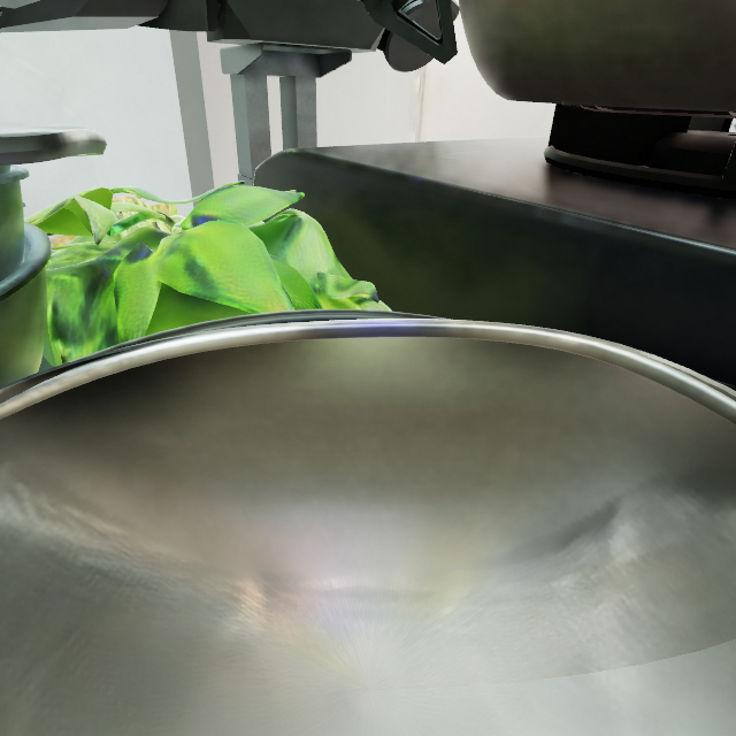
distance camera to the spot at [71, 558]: 94 mm.
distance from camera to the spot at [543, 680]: 95 mm.
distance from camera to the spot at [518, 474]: 126 mm.
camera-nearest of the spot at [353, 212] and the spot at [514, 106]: The spot at [353, 212].
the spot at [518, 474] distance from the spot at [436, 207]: 100 mm.
